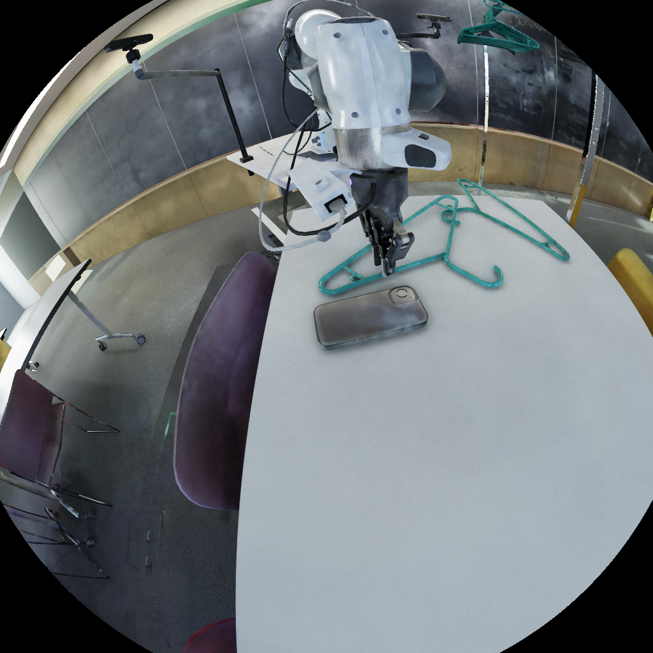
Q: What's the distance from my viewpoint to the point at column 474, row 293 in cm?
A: 34.4
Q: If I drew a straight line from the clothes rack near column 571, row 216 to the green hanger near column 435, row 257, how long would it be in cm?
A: 49.4
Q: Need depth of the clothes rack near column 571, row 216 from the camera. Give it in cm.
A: 40.2
